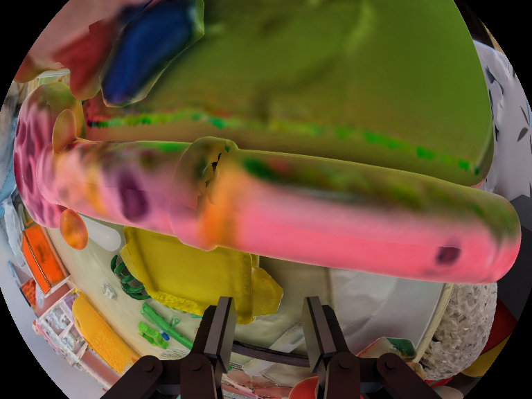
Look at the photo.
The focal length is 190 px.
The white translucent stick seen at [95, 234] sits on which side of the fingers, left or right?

Left

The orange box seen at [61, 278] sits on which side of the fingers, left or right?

Left

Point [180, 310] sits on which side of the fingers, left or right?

Left

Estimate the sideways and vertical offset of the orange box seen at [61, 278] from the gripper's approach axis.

36.7 cm left, 10.4 cm down

